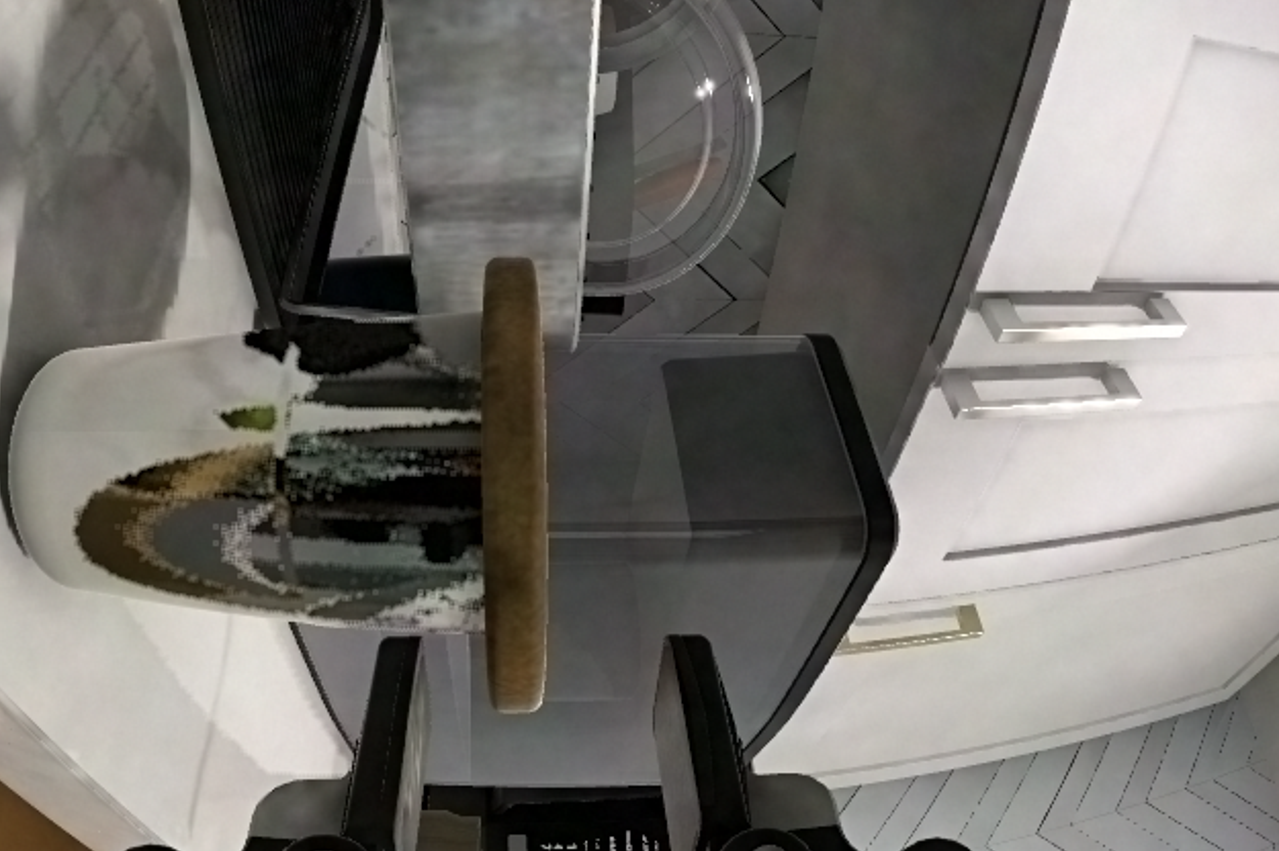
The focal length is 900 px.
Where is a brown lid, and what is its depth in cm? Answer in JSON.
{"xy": [518, 645], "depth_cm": 14.6}
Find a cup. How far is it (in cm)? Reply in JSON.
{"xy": [195, 475], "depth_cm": 15.2}
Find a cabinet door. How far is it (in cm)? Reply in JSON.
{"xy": [1253, 131], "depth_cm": 39.8}
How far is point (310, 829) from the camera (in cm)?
9.6
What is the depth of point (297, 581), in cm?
15.5
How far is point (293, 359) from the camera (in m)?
0.16
